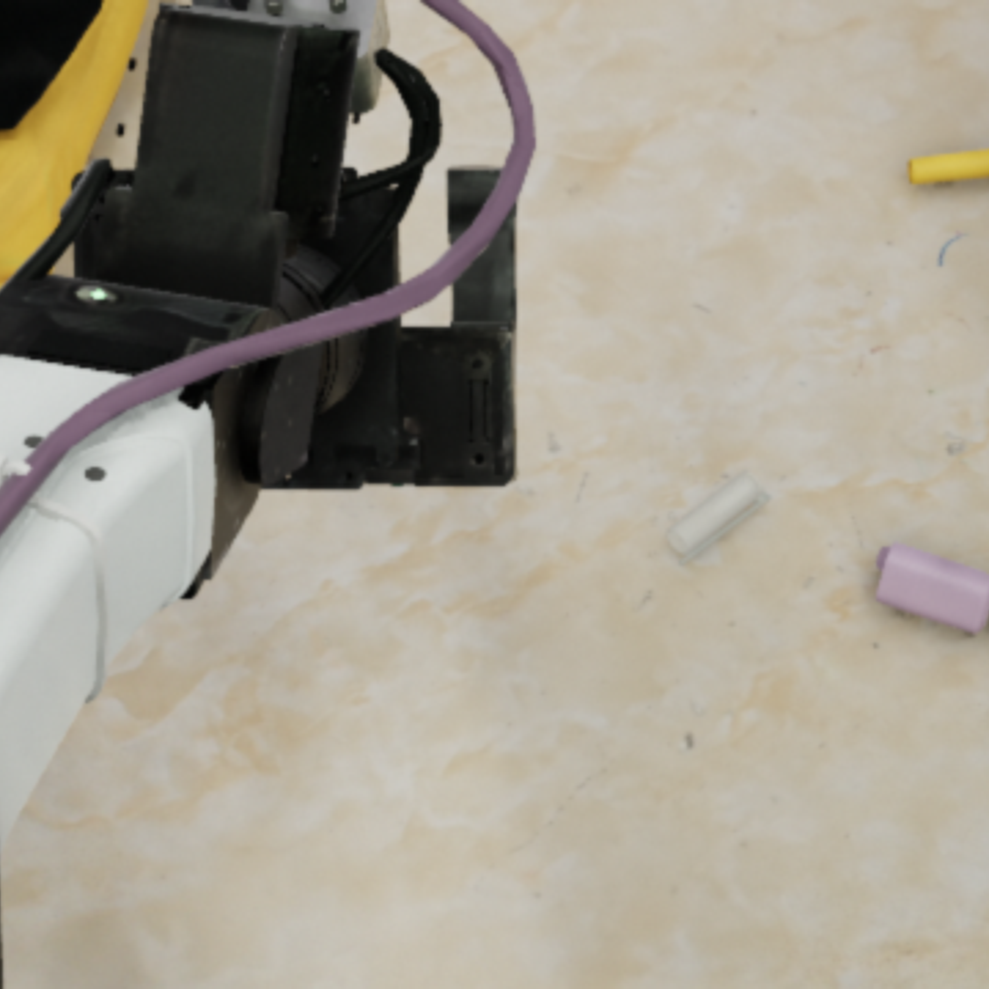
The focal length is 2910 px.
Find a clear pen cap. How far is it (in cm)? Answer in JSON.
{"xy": [699, 520], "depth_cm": 110.6}
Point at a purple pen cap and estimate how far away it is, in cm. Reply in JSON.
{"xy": [960, 608], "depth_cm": 106.9}
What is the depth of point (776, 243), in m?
1.200
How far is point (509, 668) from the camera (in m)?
1.090
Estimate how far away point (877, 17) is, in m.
1.269
